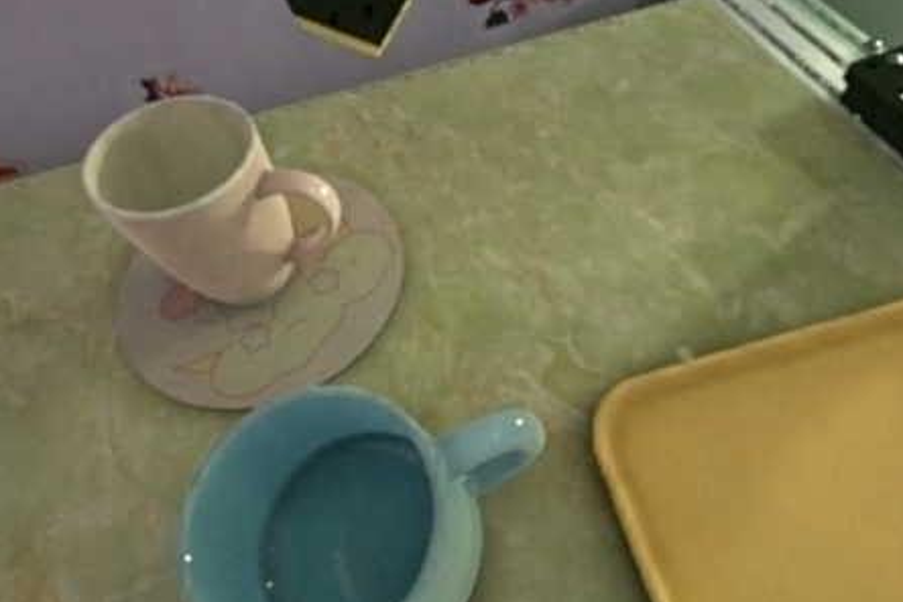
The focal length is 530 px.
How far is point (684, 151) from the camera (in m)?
0.39
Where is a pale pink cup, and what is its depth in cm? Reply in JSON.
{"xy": [175, 167], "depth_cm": 29.8}
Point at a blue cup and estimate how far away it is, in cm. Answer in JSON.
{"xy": [308, 503], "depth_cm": 25.2}
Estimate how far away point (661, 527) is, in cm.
25.5
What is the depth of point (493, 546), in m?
0.26
